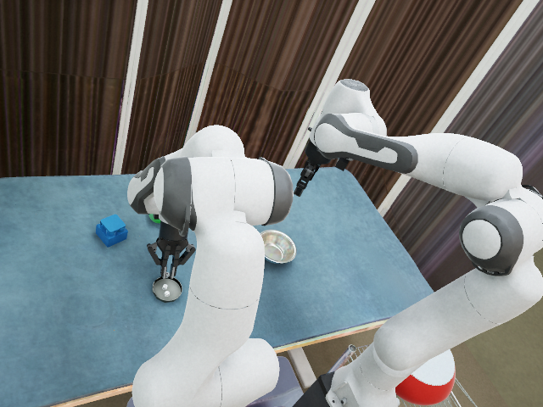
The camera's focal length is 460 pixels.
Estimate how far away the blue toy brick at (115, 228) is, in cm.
130.3
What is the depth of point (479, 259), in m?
0.773
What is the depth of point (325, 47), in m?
1.759
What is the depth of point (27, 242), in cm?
124.2
